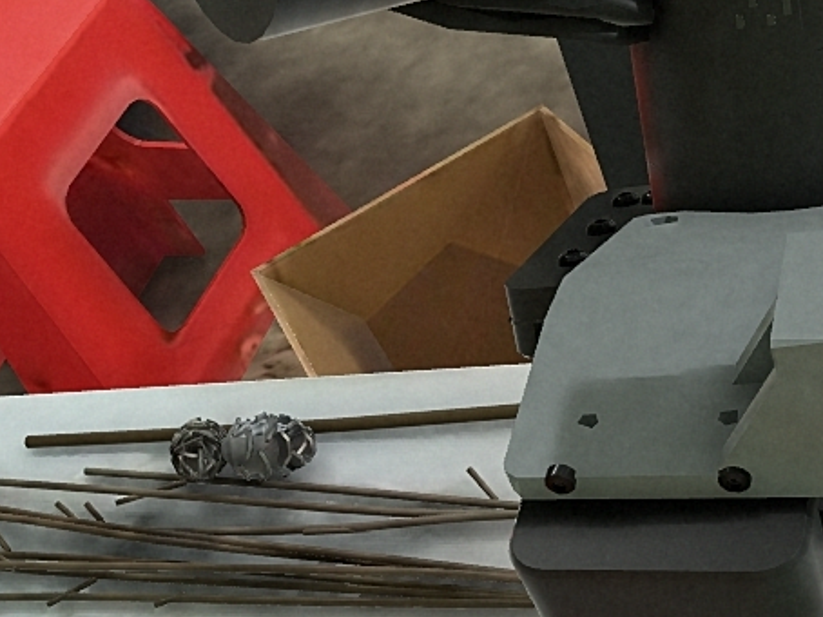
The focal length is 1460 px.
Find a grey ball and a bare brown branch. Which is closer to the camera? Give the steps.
Grey ball: at (267, 443), depth ≈ 46.8 cm
Bare brown branch: at (470, 572), depth ≈ 42.1 cm
Depths: 42.1 < 46.8
Closer: bare brown branch
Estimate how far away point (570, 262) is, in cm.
26.2
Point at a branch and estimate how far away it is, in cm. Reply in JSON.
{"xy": [385, 423], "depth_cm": 47.4}
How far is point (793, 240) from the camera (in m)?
0.180
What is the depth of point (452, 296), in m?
1.384
